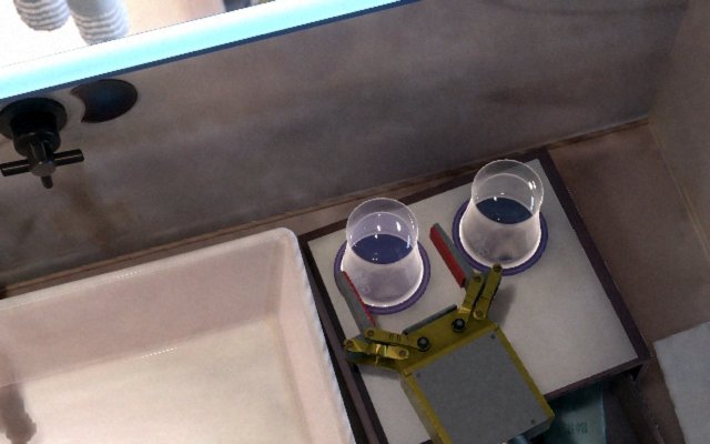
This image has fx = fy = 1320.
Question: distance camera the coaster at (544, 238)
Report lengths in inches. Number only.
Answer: 48.2

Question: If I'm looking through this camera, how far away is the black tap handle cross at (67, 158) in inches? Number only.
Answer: 41.4

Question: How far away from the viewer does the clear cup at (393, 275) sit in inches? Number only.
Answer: 45.4

